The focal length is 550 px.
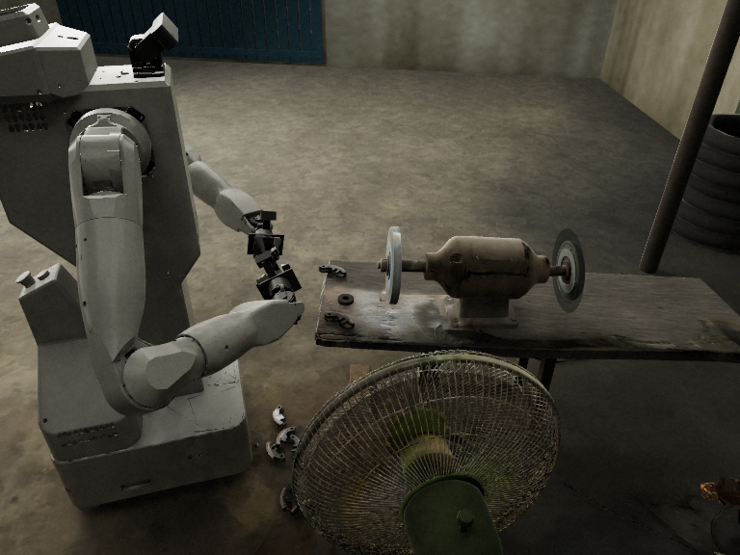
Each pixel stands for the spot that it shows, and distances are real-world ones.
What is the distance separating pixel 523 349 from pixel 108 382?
99.0 centimetres

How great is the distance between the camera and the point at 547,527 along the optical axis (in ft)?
5.02

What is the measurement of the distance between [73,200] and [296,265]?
166.2cm

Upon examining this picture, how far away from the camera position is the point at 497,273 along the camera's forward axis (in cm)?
140.5

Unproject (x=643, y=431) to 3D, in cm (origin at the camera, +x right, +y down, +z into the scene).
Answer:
(90.1, 50.7, 182.1)

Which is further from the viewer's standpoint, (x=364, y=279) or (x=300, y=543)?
(x=364, y=279)

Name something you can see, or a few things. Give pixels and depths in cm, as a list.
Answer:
- beige grinder motor [480, 271]: 140.0 cm
- grey grinding wheel [565, 291]: 151.1 cm

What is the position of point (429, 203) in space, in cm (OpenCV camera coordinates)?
(34.8, -43.3, 324.2)

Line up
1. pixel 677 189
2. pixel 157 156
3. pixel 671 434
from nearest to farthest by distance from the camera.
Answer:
1. pixel 157 156
2. pixel 671 434
3. pixel 677 189

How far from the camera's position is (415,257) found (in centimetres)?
272.8

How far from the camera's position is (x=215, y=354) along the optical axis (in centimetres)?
107.4

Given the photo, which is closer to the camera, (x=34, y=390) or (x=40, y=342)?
(x=40, y=342)

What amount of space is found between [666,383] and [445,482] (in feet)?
4.88

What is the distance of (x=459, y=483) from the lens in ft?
2.86

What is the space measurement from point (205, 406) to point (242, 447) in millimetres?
157

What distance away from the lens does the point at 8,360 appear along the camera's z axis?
2067 millimetres

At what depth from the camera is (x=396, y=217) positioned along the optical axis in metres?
3.09

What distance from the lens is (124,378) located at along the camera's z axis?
3.033 ft
